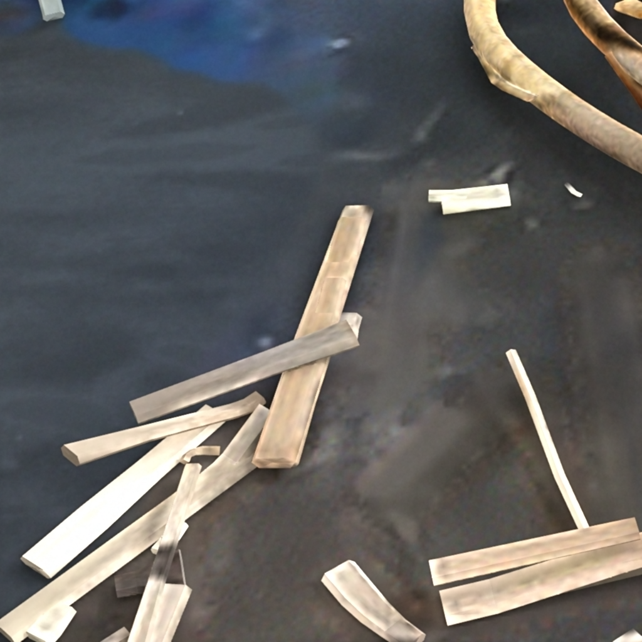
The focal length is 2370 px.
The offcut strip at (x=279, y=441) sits 53.8 centimeters from the camera.
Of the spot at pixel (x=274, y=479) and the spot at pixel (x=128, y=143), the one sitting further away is the spot at pixel (x=128, y=143).
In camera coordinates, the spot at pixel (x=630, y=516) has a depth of 51.4 centimeters.
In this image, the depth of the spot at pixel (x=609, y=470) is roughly 52.6 centimeters.
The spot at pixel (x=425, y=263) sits 59.1 centimeters from the camera.
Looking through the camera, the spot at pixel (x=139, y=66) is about 68.2 centimeters away.
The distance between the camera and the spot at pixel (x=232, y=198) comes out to 62.7 centimeters.
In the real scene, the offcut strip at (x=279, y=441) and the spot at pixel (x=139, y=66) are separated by 18.1 centimeters, point to point.
